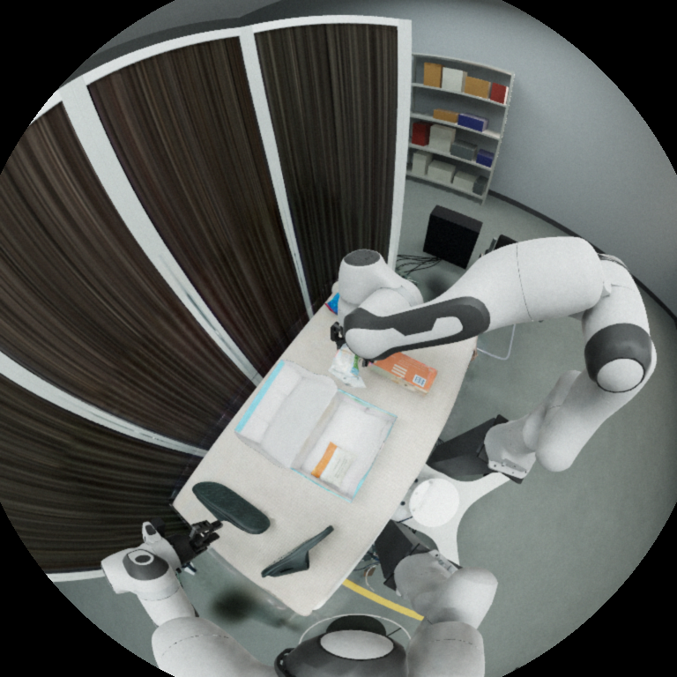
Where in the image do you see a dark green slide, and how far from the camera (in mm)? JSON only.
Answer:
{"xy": [241, 510], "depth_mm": 616}

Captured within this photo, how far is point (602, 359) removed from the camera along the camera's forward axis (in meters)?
0.183

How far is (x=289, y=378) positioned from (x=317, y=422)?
20.2 centimetres

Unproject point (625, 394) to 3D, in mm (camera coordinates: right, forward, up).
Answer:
(446, 216, -87)

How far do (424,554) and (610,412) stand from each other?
622 millimetres

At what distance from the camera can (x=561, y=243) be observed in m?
0.211

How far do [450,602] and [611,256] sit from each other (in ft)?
2.008

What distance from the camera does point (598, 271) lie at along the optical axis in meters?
0.181

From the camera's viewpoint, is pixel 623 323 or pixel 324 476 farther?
pixel 324 476

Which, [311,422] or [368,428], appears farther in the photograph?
[368,428]

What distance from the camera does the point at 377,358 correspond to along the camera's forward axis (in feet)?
1.427

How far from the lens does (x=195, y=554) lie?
418mm

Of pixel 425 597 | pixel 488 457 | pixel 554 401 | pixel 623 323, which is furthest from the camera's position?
pixel 488 457

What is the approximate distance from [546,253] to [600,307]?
104 mm

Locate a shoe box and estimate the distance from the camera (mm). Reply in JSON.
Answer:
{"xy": [310, 415], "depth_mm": 738}

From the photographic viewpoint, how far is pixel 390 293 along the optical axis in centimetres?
44.7

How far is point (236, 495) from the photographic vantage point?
0.675 metres

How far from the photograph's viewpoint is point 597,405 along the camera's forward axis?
0.273 meters

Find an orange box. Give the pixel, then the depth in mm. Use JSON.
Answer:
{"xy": [401, 369], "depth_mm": 821}

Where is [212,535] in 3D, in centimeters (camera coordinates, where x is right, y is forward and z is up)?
(-33.7, 49.2, -52.5)
